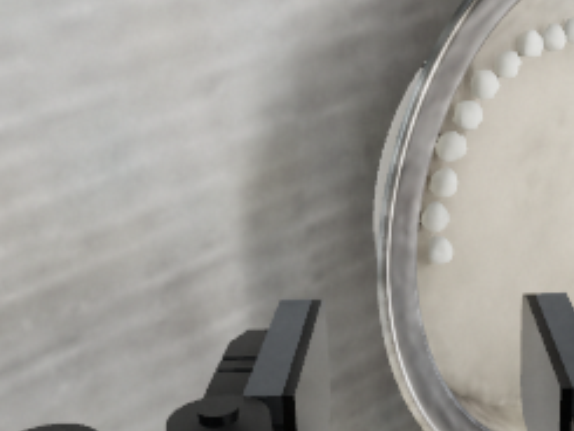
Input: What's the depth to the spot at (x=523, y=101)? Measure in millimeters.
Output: Around 221mm.
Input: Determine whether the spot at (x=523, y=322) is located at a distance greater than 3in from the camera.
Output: Yes
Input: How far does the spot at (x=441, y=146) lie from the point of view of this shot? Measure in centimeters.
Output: Maybe 20.6cm.
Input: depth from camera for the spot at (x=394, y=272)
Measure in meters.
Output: I'd estimate 0.187m.
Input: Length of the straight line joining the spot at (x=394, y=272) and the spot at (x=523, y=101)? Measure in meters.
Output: Around 0.061m, point to point.
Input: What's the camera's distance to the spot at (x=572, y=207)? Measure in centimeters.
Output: Its depth is about 23.8cm.
